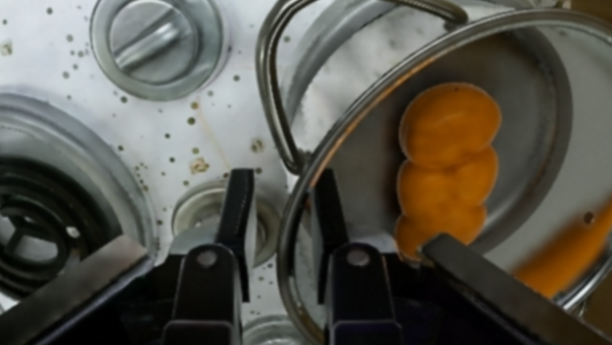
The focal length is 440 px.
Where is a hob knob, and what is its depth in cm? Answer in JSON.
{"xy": [157, 28], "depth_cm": 14.3}
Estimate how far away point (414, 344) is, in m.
0.087
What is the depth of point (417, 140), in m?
0.140
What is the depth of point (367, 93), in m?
0.089
